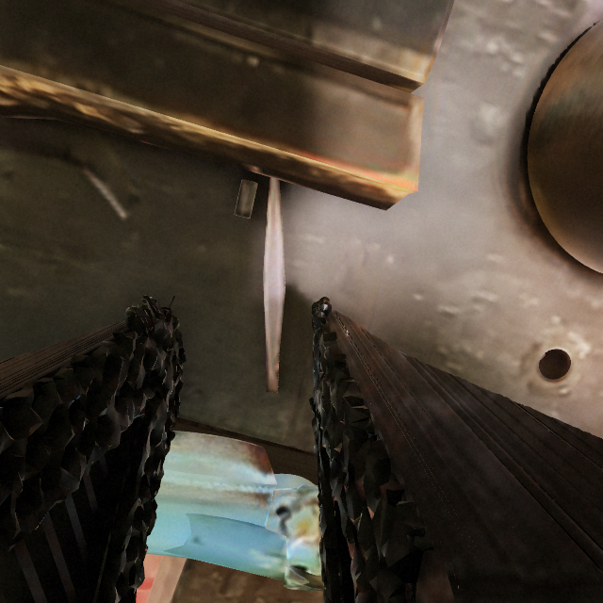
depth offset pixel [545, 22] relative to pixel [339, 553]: 42 millimeters
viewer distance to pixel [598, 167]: 91 millimeters
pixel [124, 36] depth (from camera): 95 millimeters
